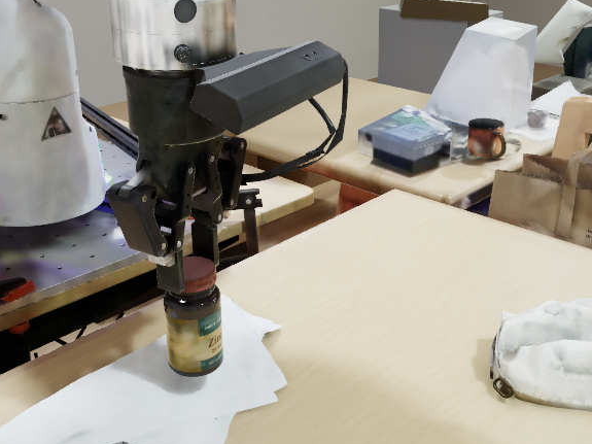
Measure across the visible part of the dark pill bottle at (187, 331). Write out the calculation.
Real span ≈ 4.5 cm
Opposite edges: (165, 333), (222, 329)
Apparent span = √((222 - 165)² + (333 - 329)²) = 57 px
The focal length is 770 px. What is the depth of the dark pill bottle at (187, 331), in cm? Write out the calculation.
Distance from the camera = focal length × real span / apparent span = 770 × 4.5 / 57 = 60.8 cm
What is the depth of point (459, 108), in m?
2.455
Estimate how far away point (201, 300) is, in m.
0.613
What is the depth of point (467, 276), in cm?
86.4
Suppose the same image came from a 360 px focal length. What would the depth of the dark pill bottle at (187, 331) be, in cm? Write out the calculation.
Distance from the camera = focal length × real span / apparent span = 360 × 4.5 / 57 = 28.4 cm
